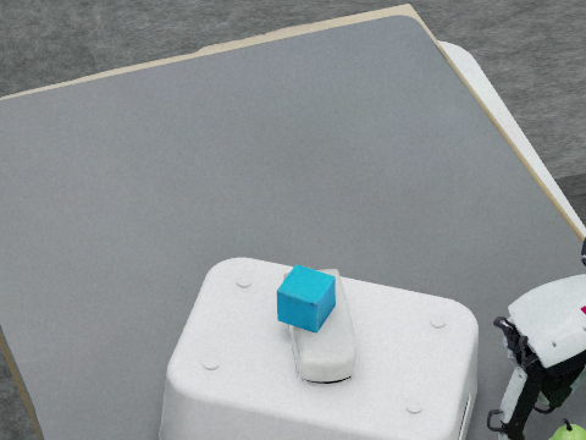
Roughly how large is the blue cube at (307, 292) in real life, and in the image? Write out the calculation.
Real size ~ 5.2 cm
Endpoints: (296, 326), (315, 270)
Apparent size = sqrt((315 - 296)**2 + (326 - 270)**2) = 59 px
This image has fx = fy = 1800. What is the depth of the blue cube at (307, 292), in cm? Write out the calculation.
Depth = focal length * real size / apparent size = 1800 * 5.2 / 59 = 158.6 cm
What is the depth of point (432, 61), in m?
2.098
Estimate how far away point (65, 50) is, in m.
3.336
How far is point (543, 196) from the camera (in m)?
1.936
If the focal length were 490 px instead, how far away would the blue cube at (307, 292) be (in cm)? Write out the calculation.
Depth = focal length * real size / apparent size = 490 * 5.2 / 59 = 43.2 cm
